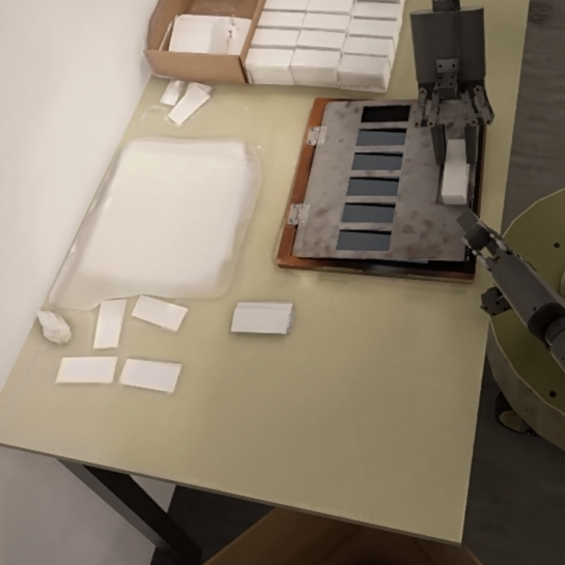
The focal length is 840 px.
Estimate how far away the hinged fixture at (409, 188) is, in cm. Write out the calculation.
Actual size: about 27.4 cm
Edge pixels: (295, 179), (481, 195)
Apparent size = sqrt((481 - 295)^2 + (195 - 179)^2) = 187 px
Depth = focal length * actual size / apparent size = 840 * 27.4 / 187 = 123.1 cm
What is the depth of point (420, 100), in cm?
115.2
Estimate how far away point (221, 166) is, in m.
1.291
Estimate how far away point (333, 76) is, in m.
1.353
